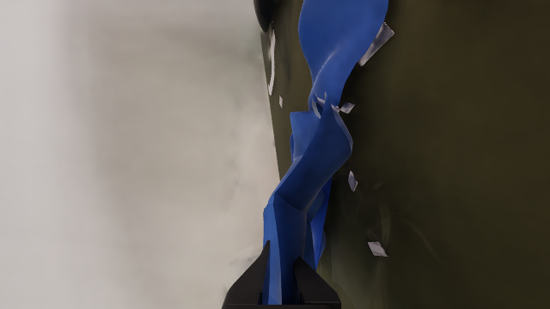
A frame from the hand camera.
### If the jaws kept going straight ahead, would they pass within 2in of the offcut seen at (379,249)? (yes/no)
No

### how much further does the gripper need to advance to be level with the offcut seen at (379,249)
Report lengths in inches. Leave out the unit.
2.5

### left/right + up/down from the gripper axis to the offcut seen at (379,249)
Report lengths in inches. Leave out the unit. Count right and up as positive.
4.9, -1.4

